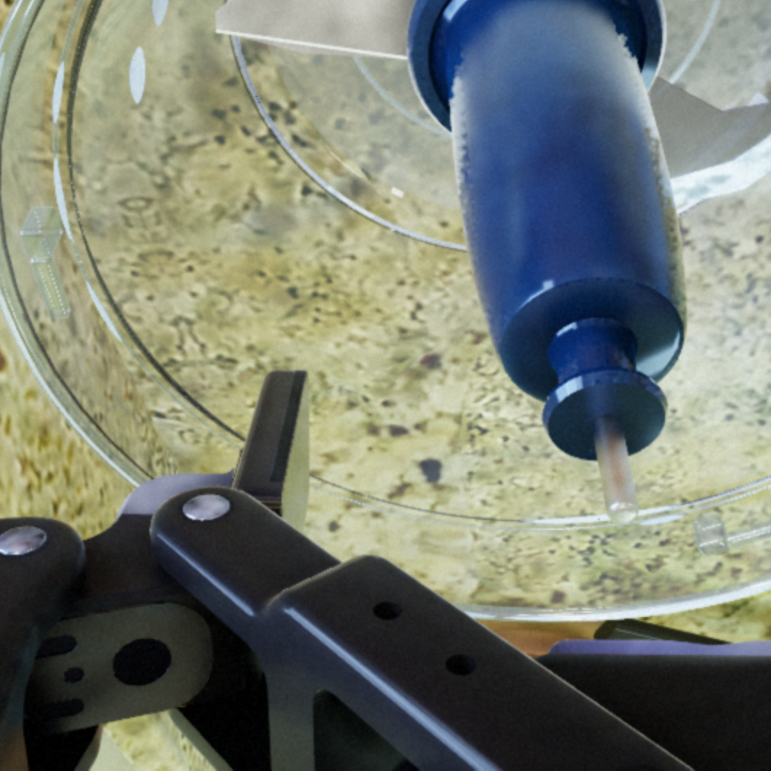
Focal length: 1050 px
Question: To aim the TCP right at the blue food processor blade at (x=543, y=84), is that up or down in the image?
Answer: Up.

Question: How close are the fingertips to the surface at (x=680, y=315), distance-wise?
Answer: 2.4 centimetres.

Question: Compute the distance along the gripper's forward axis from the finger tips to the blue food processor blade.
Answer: 5.9 centimetres.

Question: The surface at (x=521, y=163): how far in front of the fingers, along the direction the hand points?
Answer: 3.9 centimetres.

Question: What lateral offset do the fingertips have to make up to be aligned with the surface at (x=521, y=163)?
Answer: 0.7 centimetres to the left.

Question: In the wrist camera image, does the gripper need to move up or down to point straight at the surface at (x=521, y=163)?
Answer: Up.

